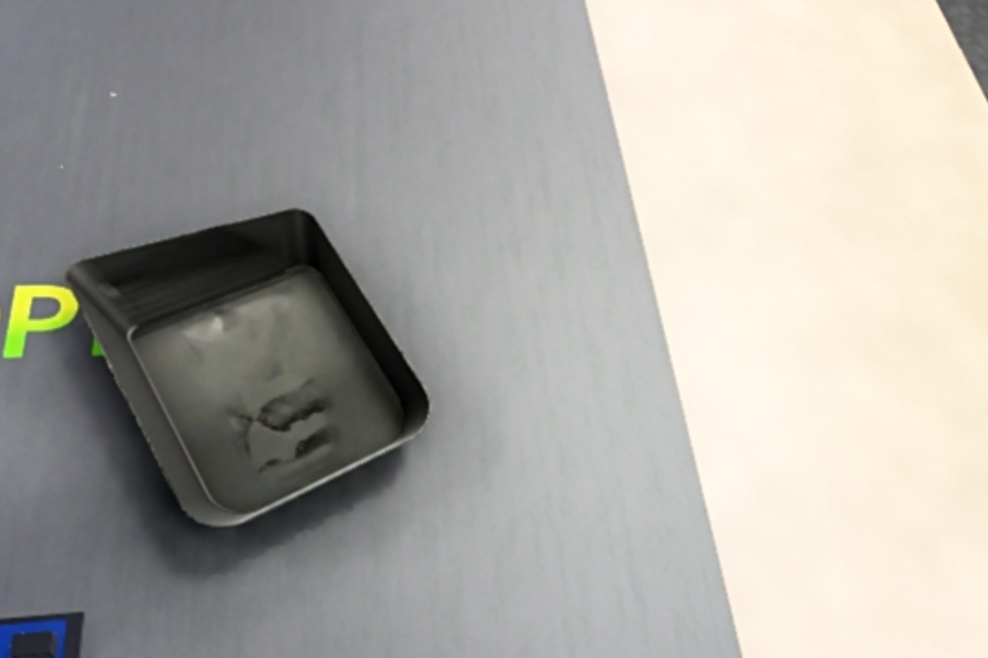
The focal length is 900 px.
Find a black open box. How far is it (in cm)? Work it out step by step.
Pixel: (275, 310)
Edge pixels: (193, 232), (322, 484)
Span in the image = √((322 − 193)² + (484 − 232)²) = 283 px
True span ≈ 13.8 cm
Distance from the camera = focal length × true span ÷ span in the image = 900 × 13.8 ÷ 283 = 43.9 cm
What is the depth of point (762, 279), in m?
0.521
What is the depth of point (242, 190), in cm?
48.9
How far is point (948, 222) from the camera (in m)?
0.568
